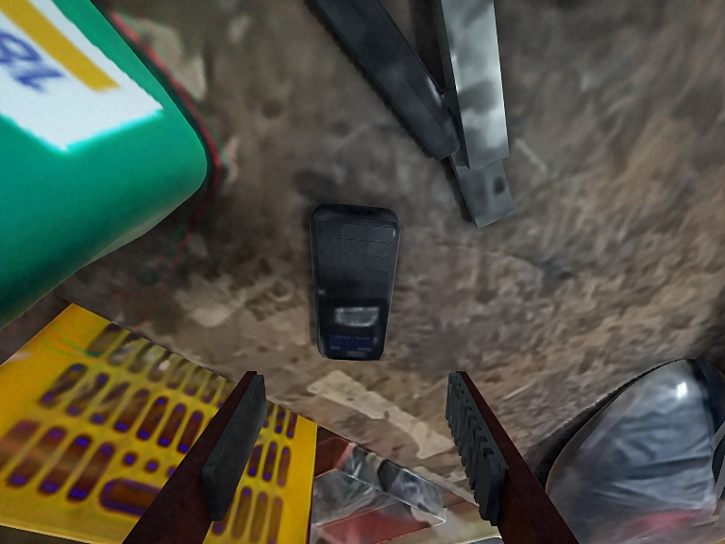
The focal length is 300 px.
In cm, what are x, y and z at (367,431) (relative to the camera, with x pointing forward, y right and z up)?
(30.4, 0.5, -15.9)

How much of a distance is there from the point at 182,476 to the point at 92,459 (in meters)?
0.226

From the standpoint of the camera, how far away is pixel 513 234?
0.580ft

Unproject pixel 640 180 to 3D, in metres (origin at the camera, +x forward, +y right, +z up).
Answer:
(0.160, 0.146, 0.048)

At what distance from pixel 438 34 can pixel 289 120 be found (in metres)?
0.070

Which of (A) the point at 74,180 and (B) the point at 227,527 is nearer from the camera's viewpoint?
(A) the point at 74,180

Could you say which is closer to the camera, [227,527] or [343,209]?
[343,209]

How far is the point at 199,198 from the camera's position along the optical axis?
15.9 centimetres

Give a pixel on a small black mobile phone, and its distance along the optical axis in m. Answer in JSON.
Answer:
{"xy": [345, 252], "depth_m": 0.166}

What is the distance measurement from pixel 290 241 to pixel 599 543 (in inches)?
18.14

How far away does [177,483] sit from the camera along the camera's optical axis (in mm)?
72

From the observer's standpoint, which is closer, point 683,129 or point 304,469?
point 683,129

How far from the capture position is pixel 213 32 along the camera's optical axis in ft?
0.392

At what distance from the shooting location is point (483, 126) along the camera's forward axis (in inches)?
5.00

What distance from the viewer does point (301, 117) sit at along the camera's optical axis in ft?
0.453

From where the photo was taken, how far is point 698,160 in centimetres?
15.4

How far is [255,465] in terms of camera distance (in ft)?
0.978

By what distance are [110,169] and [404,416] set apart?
28.3cm
